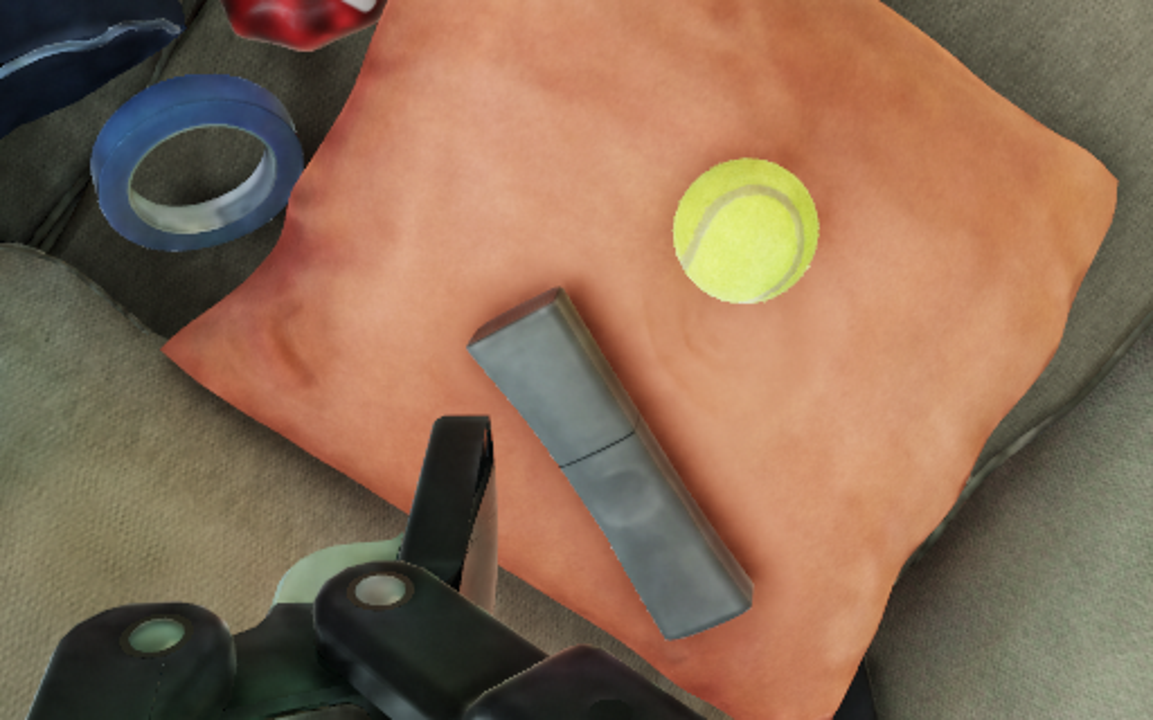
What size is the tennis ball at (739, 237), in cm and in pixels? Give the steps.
Actual size ≈ 6.3 cm
Edges: (694, 283), (797, 180)
Size in pixels = sqrt((797 - 694)^2 + (283 - 180)^2) = 146 px
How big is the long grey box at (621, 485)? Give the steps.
Actual size ≈ 19.2 cm
Edges: (508, 309), (713, 627)
Size in pixels = sqrt((713 - 508)^2 + (627 - 309)^2) = 378 px
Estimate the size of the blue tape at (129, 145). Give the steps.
Actual size ≈ 10.6 cm
Edges: (96, 194), (294, 128)
Size in pixels = sqrt((294 - 96)^2 + (194 - 128)^2) = 209 px
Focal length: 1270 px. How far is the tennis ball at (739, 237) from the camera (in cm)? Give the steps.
Distance = focal length * actual size / size in pixels = 1270 * 6.3 / 146 = 54.8 cm
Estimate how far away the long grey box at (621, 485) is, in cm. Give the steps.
Distance = focal length * actual size / size in pixels = 1270 * 19.2 / 378 = 64.5 cm
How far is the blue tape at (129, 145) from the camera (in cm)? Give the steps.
Distance = focal length * actual size / size in pixels = 1270 * 10.6 / 209 = 64.4 cm
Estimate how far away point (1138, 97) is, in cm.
71.4
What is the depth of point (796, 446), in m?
0.632
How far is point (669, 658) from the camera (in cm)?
68.5
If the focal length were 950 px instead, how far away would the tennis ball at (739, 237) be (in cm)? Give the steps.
Distance = focal length * actual size / size in pixels = 950 * 6.3 / 146 = 41.0 cm
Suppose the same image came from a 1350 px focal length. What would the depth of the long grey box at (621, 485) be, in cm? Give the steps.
Distance = focal length * actual size / size in pixels = 1350 * 19.2 / 378 = 68.6 cm
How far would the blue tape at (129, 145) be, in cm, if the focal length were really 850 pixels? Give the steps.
Distance = focal length * actual size / size in pixels = 850 * 10.6 / 209 = 43.1 cm
